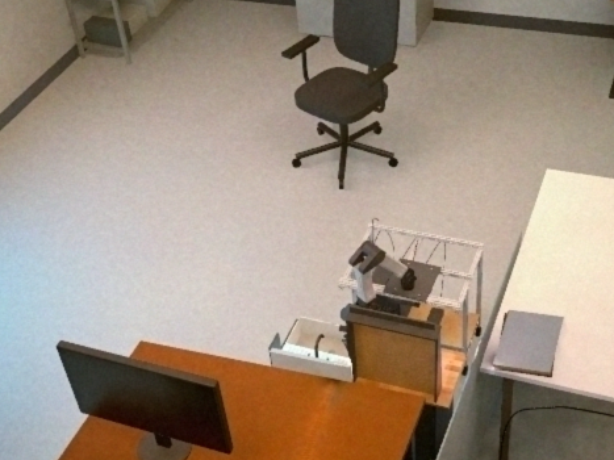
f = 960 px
Q1. Measure the straight-line distance from the spot at pixel (451, 316) to the laptop located at (527, 331). Report lengths in m. A rough figure will do.
A1. Roughly 0.9 m.

Q2. Camera-to-laptop located at (527, 331) range (m)? A rough figure will do.
A2. Roughly 3.7 m.

Q3. Distance of the spot at pixel (475, 314) relative to the spot at pixel (322, 330) (m)? A rough figure will do.
A3. Roughly 0.8 m.

Q4. How much is the distance from the spot at pixel (313, 364) to the spot at pixel (413, 203) (m)? A rough figure will do.
A4. Roughly 1.9 m.

Q5. Estimate how far from the lens the spot at pixel (55, 309) is. Report lengths in m. A rough figure will do.
A5. Roughly 5.1 m.

